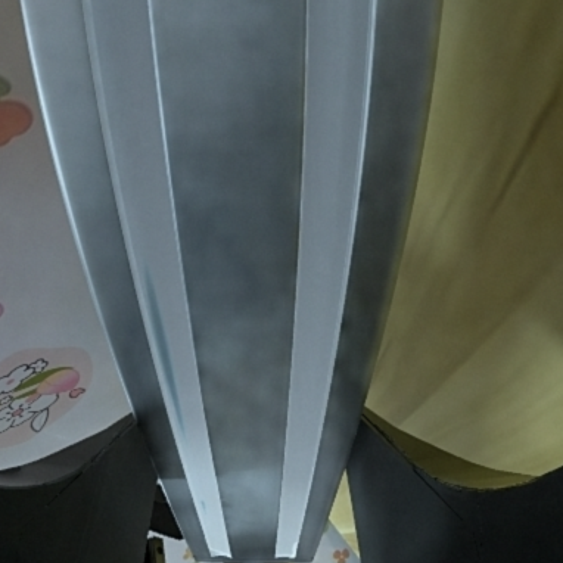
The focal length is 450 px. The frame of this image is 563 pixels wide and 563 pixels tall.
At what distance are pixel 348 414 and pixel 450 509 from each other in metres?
0.048

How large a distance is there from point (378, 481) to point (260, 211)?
7.1cm

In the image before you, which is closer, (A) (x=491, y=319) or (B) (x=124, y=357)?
(B) (x=124, y=357)

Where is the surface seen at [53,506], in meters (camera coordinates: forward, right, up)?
(0.062, -0.038, -0.037)

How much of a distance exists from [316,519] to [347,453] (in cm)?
5.0

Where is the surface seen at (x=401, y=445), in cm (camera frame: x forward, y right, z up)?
(9.2, 2.7, -3.5)

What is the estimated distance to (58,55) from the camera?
0.177 feet

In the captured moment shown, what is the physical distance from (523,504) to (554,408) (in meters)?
0.152

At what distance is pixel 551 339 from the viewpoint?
15.2 centimetres

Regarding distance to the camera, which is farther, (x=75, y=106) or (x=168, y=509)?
(x=168, y=509)

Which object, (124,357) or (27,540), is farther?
(124,357)

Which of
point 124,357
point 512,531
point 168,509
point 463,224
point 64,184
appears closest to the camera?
point 512,531

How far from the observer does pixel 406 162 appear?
68 millimetres

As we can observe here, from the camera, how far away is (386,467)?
0.308 feet

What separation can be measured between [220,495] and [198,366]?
6.6cm

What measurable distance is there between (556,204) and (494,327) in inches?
2.72

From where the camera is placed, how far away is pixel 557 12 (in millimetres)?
92

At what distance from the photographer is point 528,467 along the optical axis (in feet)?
0.634

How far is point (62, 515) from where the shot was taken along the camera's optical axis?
0.211 feet

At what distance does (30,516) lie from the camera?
2.13 inches

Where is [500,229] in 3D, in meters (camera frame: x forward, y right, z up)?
(0.152, 0.080, 0.021)

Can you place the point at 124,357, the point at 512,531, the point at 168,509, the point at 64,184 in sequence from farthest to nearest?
the point at 168,509
the point at 124,357
the point at 64,184
the point at 512,531

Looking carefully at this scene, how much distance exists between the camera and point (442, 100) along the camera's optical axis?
14.5cm
